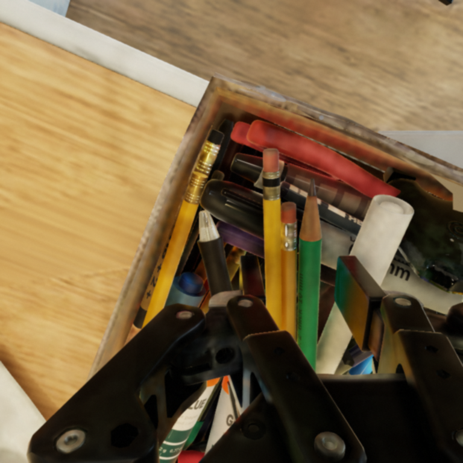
Prompt: Is the gripper lined up with the yellow pencil at <289, 318> to within 1 centimetre? (yes/no)
Response: no

Prompt: The green pencil at <312, 263>: how far in front of the fingers, along the direction the hand points? [centimetres]
Response: 0.7 centimetres

Prompt: The long yellow pencil at <270, 208> relative to the end effector axis, up/down, as seen from the wrist camera? [centimetres]
Response: 2.7 centimetres up

Prompt: How far would my fingertips travel in a straight line to get to point <266, 228>? [centimetres]
Response: 2.4 centimetres

Prompt: Which direction and how far sideways to align the fingertips with the green pencil at <312, 263>? [centimetres]
Response: 0.8 centimetres right

Prompt: How much does the wrist need to advance for the fingertips to be even with point <136, 231>? [centimetres]
Response: 9.0 centimetres

Prompt: Tell me how to nudge the arm so it's aiming right at point <170, 152>. [centimetres]
Response: 6.3 centimetres left, 3.8 centimetres up

